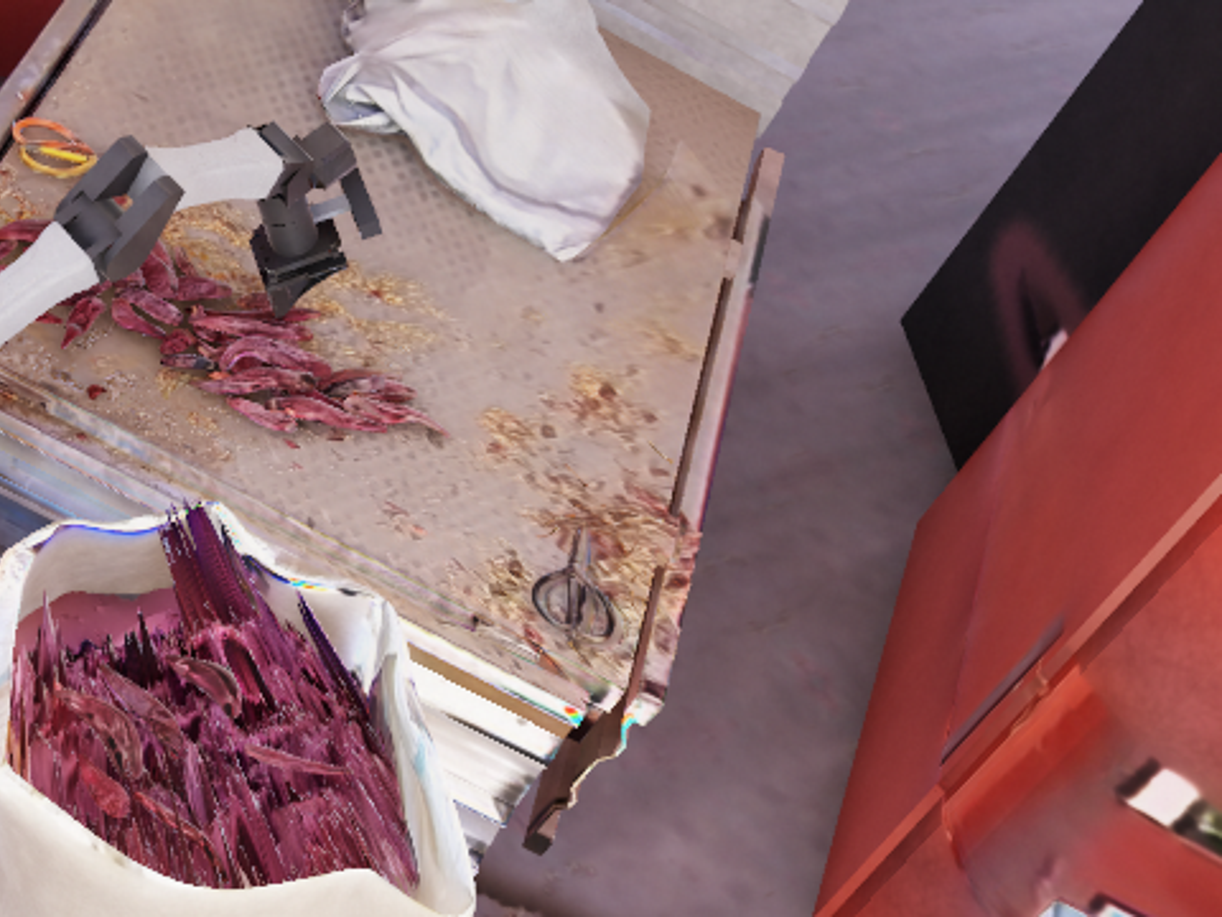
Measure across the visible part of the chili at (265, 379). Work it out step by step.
True size ≈ 15.5 cm
Edges: (189, 383), (315, 378)
Size in the image = √((315 − 189)² + (383 − 378)²) = 126 px
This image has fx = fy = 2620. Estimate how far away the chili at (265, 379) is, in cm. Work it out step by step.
Depth = focal length × true size / size in the image = 2620 × 15.5 / 126 = 322.3 cm
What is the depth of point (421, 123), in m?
3.609
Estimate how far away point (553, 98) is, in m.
3.753
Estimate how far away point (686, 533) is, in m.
3.304
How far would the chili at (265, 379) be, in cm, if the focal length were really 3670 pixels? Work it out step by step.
Depth = focal length × true size / size in the image = 3670 × 15.5 / 126 = 451.5 cm
